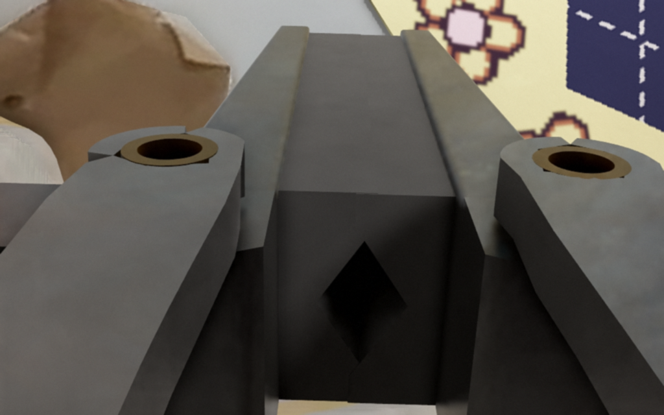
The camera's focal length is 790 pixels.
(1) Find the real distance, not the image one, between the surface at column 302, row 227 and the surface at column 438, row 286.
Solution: approx. 1.2 centimetres
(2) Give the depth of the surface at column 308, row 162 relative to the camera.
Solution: approx. 6.5 centimetres
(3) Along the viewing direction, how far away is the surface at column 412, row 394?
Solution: approx. 6.7 centimetres
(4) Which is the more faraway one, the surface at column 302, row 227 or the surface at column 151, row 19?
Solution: the surface at column 151, row 19
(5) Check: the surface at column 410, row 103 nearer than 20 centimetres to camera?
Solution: yes
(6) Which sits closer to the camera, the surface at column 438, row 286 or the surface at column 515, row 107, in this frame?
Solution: the surface at column 438, row 286
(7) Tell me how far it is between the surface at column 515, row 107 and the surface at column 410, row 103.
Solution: approx. 15.2 centimetres
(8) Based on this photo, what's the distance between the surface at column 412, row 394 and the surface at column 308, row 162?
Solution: approx. 2.1 centimetres
